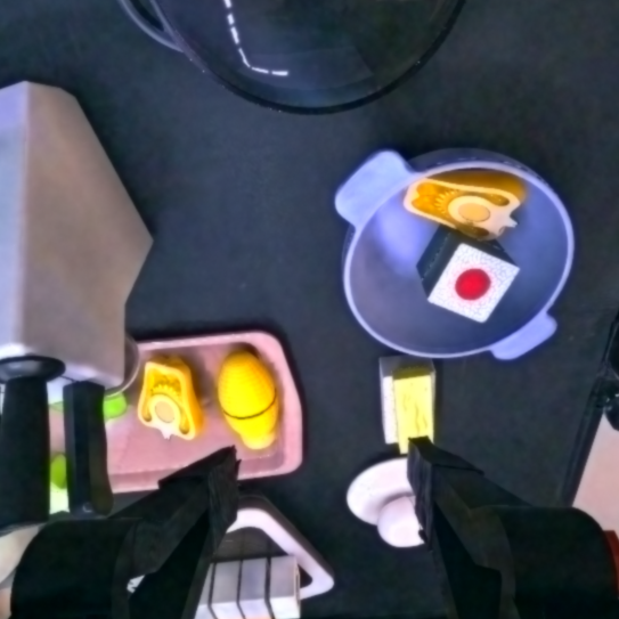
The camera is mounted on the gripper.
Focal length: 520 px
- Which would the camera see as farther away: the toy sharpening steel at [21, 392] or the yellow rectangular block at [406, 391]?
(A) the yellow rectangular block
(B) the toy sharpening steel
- (A) the yellow rectangular block
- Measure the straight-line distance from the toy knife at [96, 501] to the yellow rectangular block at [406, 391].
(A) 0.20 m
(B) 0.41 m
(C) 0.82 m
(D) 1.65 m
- (A) 0.20 m
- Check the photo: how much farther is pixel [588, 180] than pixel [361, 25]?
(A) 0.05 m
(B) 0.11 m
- (B) 0.11 m
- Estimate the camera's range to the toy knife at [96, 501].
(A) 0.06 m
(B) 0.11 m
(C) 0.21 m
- (C) 0.21 m
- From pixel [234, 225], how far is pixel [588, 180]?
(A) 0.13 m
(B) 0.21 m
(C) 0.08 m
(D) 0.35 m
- (B) 0.21 m
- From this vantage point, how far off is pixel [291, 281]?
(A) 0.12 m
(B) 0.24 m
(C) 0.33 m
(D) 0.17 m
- (C) 0.33 m
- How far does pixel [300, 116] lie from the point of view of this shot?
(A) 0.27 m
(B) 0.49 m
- (A) 0.27 m
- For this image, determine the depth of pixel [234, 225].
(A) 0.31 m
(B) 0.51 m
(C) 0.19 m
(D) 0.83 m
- (A) 0.31 m
